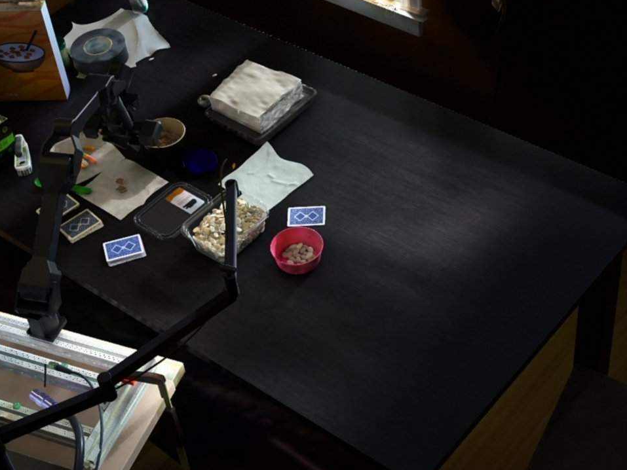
Input: Next, the distance between the white napkin at (x=134, y=178) and the orange cereal box at (x=28, y=59). [metres] Number only.
Output: 0.5
Input: Find the distance between the spot at (x=361, y=158) and the pink bowl at (x=289, y=233). [metres] Number only.
Output: 0.3
Input: what depth is the white napkin at (x=134, y=178) at
[metres] Number only.
Output: 3.1
Input: Where along the depth axis is the pink bowl at (x=289, y=233), counting from the camera, in metres? Number only.
Output: 2.8
Input: Tell me the distance from the viewpoint to the orange cereal box at (x=28, y=59). [metres] Number only.
Output: 3.2
Input: Roughly how far is the spot at (x=590, y=302) from the spot at (x=477, y=400) in the actual scene, in metres? Number only.
Output: 0.7
Input: From the camera, how far is the spot at (x=429, y=179), in metres? Number only.
Output: 3.0
